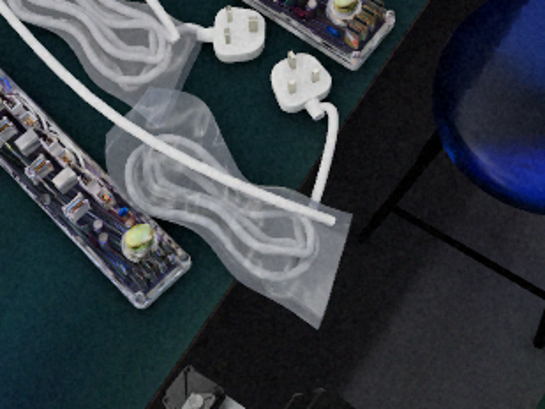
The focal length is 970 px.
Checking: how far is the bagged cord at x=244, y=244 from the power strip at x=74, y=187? 0.5 ft
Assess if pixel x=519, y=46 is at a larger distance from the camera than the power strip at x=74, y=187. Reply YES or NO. YES
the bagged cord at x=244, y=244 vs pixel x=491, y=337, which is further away pixel x=491, y=337
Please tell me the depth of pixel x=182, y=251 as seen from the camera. 2.7 ft
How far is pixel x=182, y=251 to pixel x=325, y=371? 2.5 ft
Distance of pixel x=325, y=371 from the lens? 5.0 ft
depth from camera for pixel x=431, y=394 4.9 ft
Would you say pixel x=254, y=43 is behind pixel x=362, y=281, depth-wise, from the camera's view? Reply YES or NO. NO
